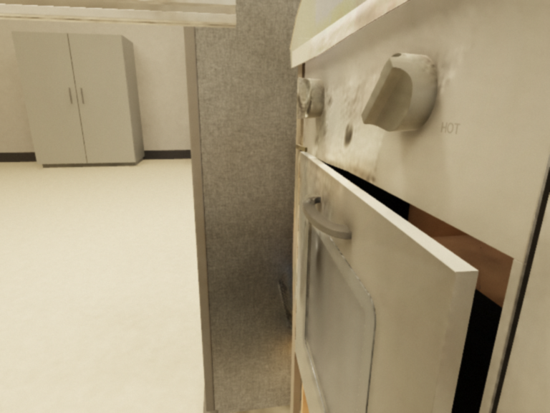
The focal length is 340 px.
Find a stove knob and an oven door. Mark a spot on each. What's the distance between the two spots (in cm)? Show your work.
Stove knob: pixel (389, 100), depth ≈ 17.7 cm
Oven door: pixel (407, 284), depth ≈ 16.2 cm
Offset in the image plane ≈ 9.2 cm
Depth offset = 17.7 − 16.2 = 1.5 cm
Distance = √(offset in the image plane² + depth offset²) = √(9.2² + 1.5²) = 9.3 cm
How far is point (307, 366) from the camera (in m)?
0.423
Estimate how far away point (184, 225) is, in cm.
180.2
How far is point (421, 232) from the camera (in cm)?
16.3
